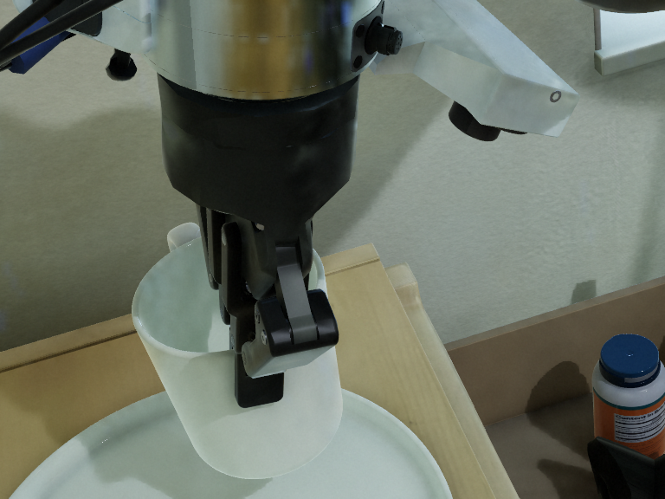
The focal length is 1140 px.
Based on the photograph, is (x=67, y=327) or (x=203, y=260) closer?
(x=203, y=260)

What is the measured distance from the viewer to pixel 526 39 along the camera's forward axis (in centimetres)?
86.2

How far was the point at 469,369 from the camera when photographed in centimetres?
84.6

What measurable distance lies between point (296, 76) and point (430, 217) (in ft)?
1.874

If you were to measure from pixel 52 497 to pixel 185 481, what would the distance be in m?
0.079

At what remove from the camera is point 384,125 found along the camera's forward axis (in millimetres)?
874

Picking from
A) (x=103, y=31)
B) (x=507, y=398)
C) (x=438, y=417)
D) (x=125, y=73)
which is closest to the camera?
(x=103, y=31)

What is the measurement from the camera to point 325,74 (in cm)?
37.7

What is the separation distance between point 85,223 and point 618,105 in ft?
1.421

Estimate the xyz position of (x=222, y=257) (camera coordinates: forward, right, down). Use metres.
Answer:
(0.454, -0.044, 0.003)

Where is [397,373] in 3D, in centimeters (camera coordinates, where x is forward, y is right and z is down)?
(70.3, 4.0, 7.7)

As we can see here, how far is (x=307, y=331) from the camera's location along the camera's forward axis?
0.422 metres

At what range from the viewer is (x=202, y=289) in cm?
58.2

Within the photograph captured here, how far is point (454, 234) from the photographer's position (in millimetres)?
951

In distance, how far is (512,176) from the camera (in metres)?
0.931

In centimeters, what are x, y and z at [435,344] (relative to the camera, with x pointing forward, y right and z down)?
(76.7, 6.9, 6.4)

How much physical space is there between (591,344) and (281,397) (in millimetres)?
410

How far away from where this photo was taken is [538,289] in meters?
1.009

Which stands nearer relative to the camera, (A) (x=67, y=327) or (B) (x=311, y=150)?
(B) (x=311, y=150)

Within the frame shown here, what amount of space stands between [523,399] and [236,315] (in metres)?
0.462

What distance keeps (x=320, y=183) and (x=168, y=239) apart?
0.205 m

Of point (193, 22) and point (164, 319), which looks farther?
point (164, 319)

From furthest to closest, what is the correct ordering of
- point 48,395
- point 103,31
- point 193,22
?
1. point 48,395
2. point 103,31
3. point 193,22
